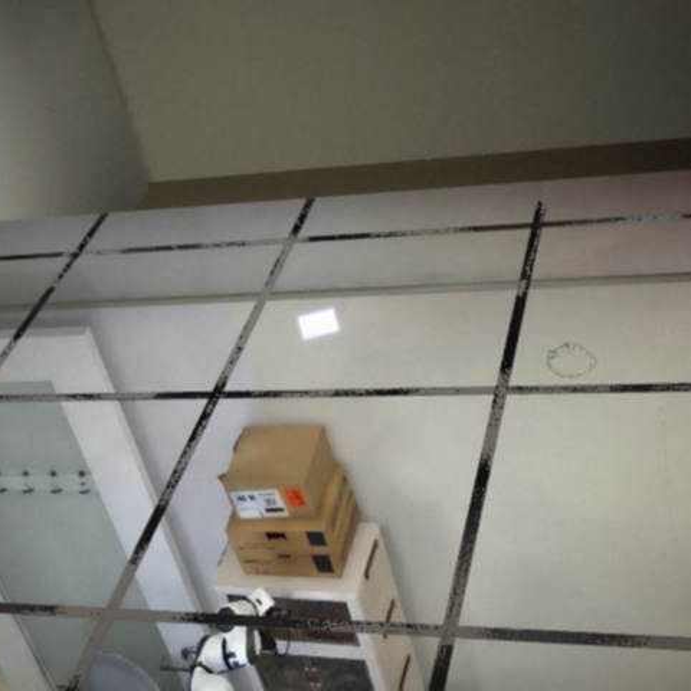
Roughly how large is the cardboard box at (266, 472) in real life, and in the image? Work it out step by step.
Actual size ~ 32.4 cm
Edge pixels: (226, 472), (332, 472)
Size in the image = 332 - 226 = 106 px
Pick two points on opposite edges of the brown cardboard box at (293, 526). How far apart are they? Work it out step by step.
Actual size ~ 36.7 cm
Edge pixels: (235, 554), (346, 503)
Size in the image = sqrt((346 - 235)**2 + (554 - 503)**2) = 122 px
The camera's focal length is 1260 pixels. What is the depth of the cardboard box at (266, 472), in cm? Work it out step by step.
Depth = focal length * actual size / size in the image = 1260 * 32.4 / 106 = 385.1 cm
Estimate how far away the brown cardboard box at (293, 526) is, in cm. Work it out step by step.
Depth = focal length * actual size / size in the image = 1260 * 36.7 / 122 = 379.0 cm
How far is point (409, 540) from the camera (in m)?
3.953
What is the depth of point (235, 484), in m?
3.634
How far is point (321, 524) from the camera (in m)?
3.631
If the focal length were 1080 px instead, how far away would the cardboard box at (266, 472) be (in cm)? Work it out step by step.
Depth = focal length * actual size / size in the image = 1080 * 32.4 / 106 = 330.1 cm
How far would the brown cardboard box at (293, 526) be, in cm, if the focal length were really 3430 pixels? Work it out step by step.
Depth = focal length * actual size / size in the image = 3430 * 36.7 / 122 = 1031.8 cm
